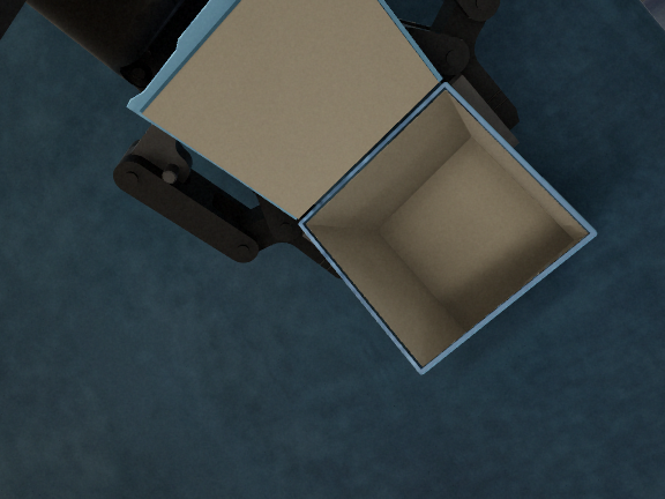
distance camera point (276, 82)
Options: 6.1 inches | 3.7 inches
6.1 inches
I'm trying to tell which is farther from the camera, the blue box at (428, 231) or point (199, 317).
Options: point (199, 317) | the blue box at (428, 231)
point (199, 317)
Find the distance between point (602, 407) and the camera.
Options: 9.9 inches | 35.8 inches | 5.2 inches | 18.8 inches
9.9 inches
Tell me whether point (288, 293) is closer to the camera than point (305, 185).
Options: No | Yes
No
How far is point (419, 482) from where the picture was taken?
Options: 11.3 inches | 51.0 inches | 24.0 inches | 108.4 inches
11.3 inches
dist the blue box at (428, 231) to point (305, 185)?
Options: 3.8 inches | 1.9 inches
3.8 inches
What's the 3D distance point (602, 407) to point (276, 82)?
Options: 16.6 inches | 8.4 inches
8.4 inches
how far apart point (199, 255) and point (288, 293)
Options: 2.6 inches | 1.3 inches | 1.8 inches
2.6 inches
